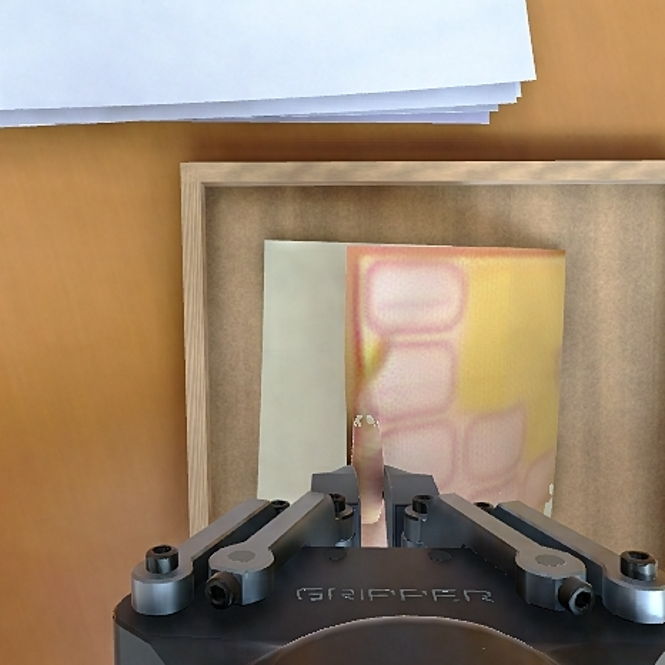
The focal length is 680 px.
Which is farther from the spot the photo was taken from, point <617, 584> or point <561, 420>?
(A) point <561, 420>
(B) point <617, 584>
(A) point <561, 420>

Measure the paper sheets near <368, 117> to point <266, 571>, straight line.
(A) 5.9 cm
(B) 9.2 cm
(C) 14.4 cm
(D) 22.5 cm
(D) 22.5 cm

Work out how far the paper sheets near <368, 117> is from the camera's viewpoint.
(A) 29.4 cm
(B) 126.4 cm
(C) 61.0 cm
(A) 29.4 cm

